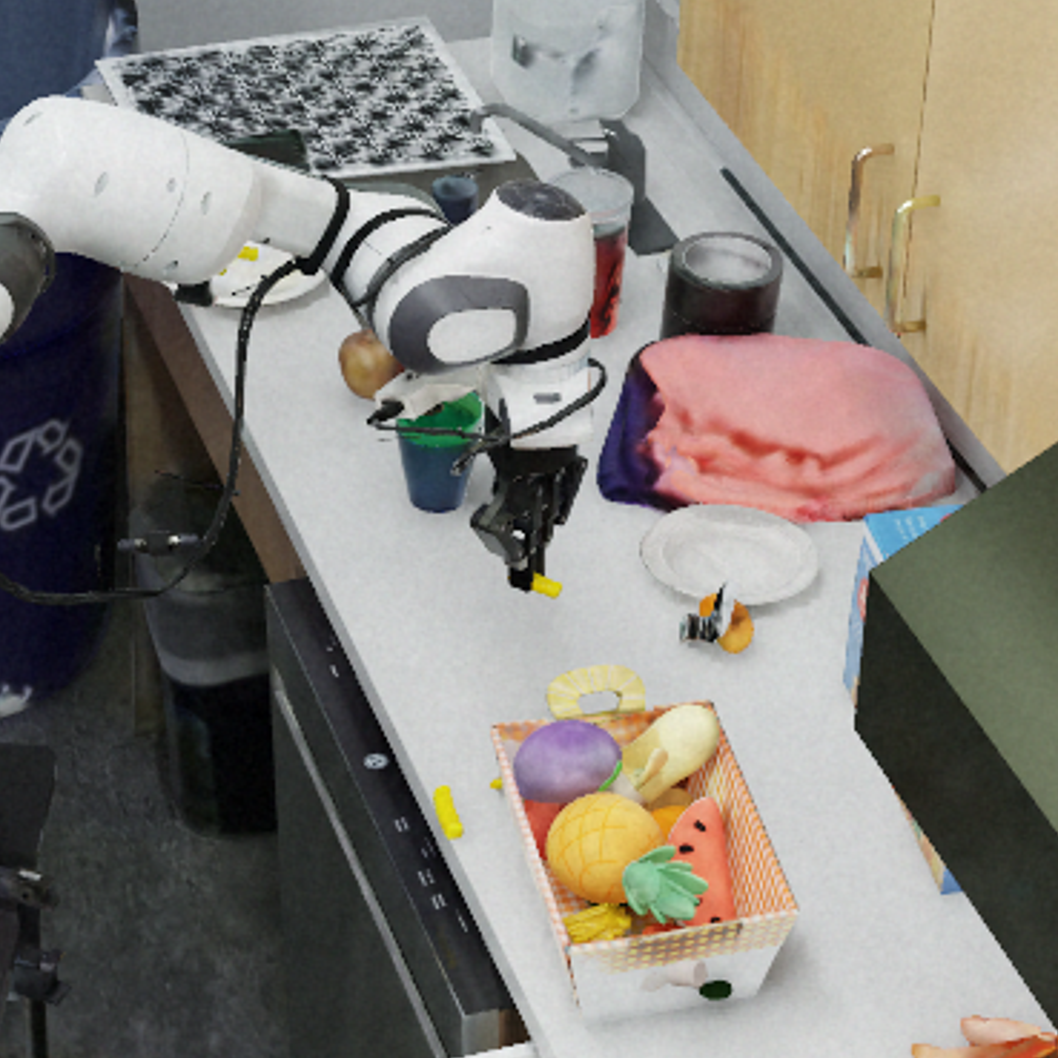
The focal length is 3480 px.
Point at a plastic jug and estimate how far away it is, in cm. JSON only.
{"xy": [594, 7], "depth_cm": 373.4}
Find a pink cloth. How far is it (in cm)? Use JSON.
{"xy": [844, 422], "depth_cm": 323.7}
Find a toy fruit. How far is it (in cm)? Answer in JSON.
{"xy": [629, 838], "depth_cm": 263.6}
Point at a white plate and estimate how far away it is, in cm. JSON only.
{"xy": [703, 551], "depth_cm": 312.4}
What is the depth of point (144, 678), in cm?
417.9
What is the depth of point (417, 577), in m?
3.063
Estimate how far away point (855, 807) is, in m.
2.832
